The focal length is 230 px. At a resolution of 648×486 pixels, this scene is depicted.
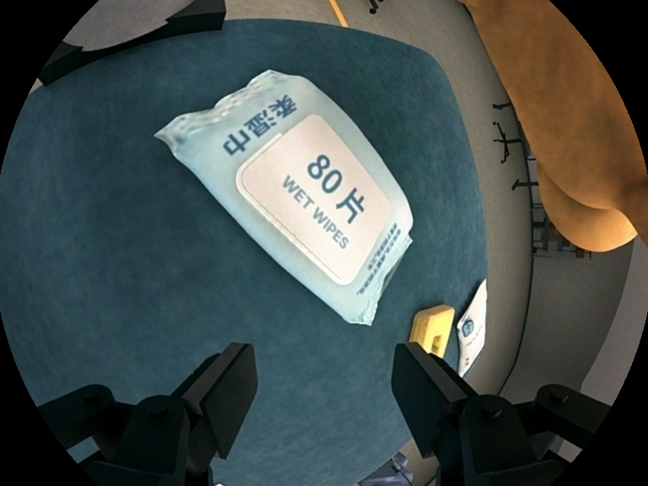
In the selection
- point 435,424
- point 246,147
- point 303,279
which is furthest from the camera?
point 303,279

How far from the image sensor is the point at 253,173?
0.106 meters

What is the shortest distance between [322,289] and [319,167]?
74 millimetres

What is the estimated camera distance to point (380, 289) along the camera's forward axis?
0.185 metres

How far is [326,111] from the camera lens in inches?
5.21

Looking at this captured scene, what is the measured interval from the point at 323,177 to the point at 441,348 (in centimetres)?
29.1

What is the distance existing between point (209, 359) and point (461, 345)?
1.421 ft

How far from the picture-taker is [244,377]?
0.200 ft

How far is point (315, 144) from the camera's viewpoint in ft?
0.413

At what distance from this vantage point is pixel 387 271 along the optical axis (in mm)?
192

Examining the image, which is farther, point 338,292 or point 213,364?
point 338,292

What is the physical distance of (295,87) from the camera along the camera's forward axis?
12.0 cm

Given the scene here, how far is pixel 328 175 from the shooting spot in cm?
13.1

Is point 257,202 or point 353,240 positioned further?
point 353,240

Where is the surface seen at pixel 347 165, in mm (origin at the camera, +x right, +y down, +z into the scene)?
(15, -49, 139)

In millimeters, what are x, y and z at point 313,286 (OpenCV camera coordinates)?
(-7, 27, 139)

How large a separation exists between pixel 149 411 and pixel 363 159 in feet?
0.538
